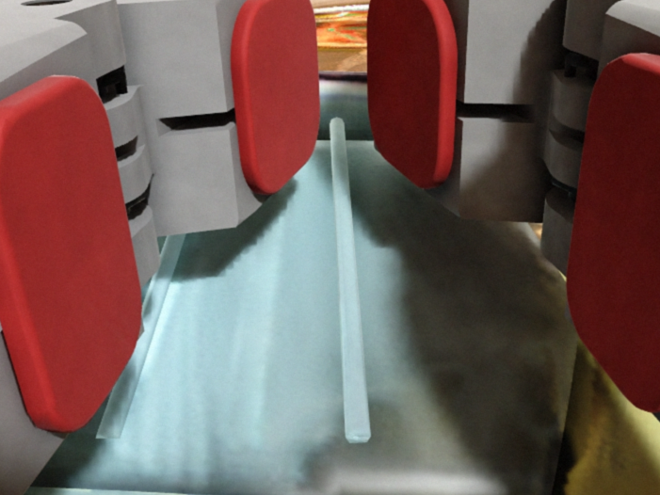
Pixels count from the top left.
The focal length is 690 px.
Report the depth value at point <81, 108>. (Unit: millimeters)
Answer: 63 millimeters
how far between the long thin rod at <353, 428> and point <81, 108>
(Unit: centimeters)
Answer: 5.8 centimeters
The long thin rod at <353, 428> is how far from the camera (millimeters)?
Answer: 98 millimeters
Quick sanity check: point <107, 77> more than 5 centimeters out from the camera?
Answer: Yes
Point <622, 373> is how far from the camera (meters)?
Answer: 0.066 meters
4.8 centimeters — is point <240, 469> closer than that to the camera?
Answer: No
